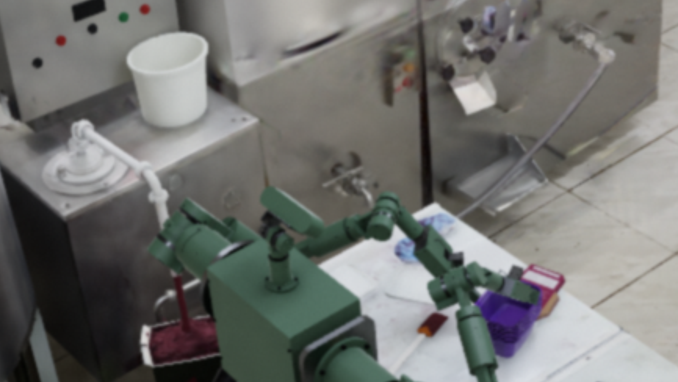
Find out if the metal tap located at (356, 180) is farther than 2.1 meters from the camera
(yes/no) Yes
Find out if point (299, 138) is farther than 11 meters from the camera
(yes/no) No
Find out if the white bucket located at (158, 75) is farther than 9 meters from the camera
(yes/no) No
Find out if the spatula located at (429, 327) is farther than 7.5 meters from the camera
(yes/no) No
